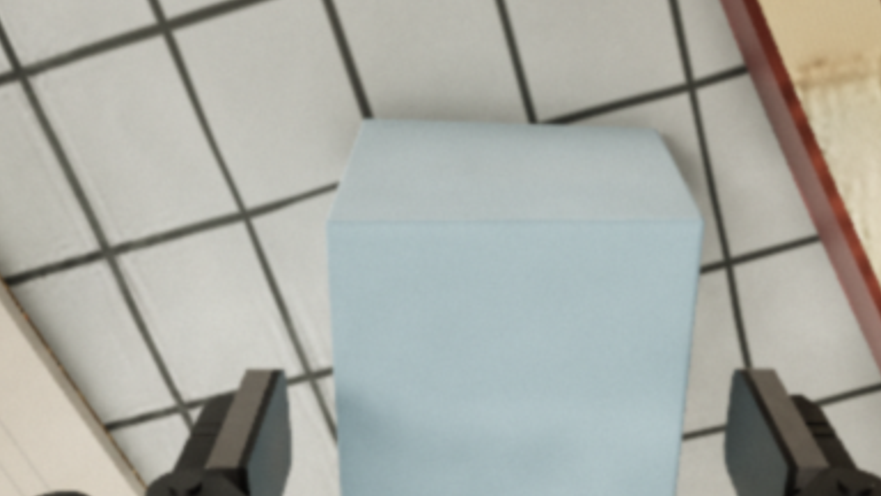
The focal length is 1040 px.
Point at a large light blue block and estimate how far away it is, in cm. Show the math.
Location: (538, 345)
Opposite edges: (330, 326), (695, 326)
Size in the image = 695 - 330 = 365 px
Actual size ≈ 6.9 cm
Distance from the camera = focal length · actual size / size in the image = 1040 · 6.9 / 365 = 19.7 cm
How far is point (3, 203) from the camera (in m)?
0.262
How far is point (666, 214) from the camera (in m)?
0.189
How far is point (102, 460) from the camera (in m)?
0.287
